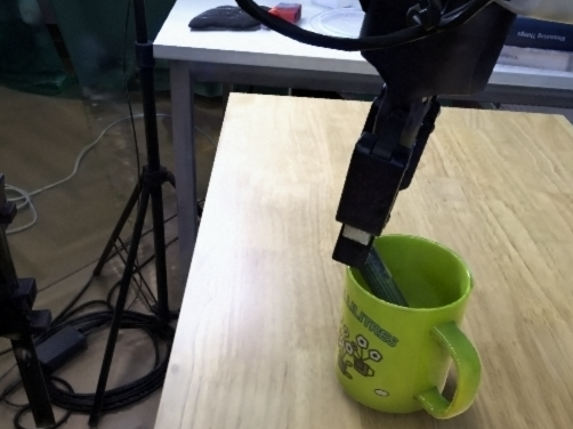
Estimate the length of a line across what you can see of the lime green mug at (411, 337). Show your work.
True span ≈ 12.4 cm
Opposite edges: (403, 412), (422, 237)
Span in the image = √((422 - 403)² + (412 - 237)²) = 176 px
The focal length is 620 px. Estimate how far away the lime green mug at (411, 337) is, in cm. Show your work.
Distance from the camera = focal length · true span / span in the image = 620 · 12.4 / 176 = 43.7 cm
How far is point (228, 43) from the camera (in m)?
0.959
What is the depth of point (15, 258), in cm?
160.9
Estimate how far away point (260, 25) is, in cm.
106.0
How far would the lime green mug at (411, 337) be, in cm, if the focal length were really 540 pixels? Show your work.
Distance from the camera = focal length · true span / span in the image = 540 · 12.4 / 176 = 38.0 cm
